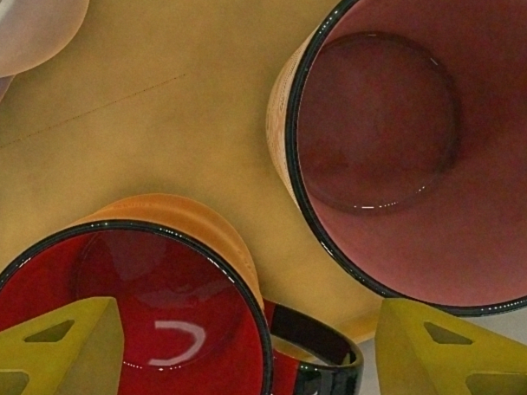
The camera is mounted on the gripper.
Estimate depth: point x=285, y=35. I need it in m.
The depth is 0.248 m.

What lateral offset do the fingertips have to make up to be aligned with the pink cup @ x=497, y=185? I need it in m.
Close to 0.085 m right.

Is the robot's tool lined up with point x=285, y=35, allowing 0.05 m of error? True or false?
true

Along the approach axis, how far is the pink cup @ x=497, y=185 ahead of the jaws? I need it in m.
Something like 0.092 m.

